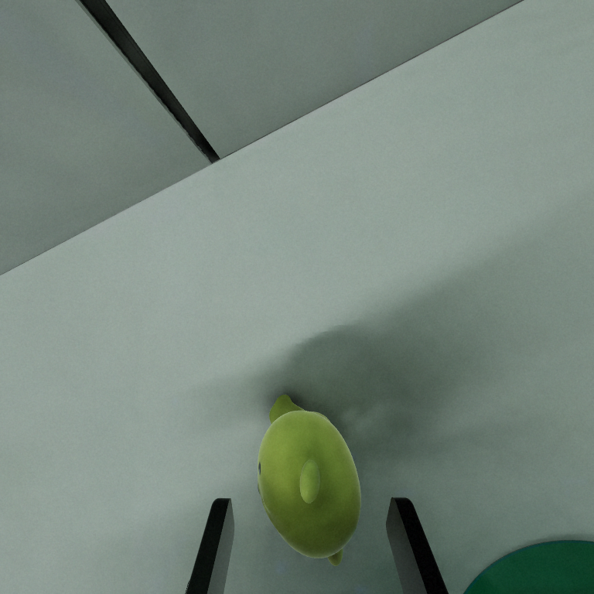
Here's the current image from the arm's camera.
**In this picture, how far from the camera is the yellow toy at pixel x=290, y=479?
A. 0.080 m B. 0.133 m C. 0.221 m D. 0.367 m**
A

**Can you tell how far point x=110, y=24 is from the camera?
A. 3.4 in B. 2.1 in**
A

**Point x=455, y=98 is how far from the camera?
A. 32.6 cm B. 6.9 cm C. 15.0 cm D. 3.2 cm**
C

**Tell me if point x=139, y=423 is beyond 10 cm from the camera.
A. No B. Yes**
B

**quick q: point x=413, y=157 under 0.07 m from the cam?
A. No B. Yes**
A

